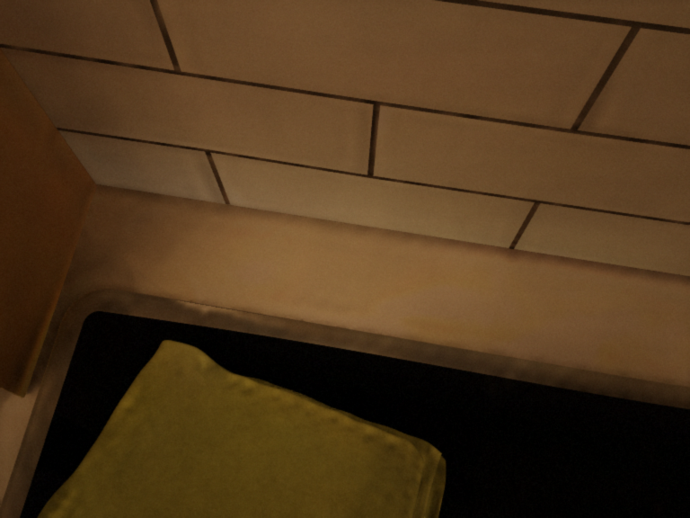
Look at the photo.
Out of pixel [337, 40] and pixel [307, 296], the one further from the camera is pixel [307, 296].
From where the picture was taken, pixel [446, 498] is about 20.1 centimeters away.
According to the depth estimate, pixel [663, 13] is 13.1 centimeters from the camera.
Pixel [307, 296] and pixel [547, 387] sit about 7.8 centimeters from each other.
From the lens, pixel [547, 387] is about 21.3 centimeters away.
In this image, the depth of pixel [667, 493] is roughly 20.2 centimeters.
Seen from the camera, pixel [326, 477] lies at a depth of 19.6 centimeters.
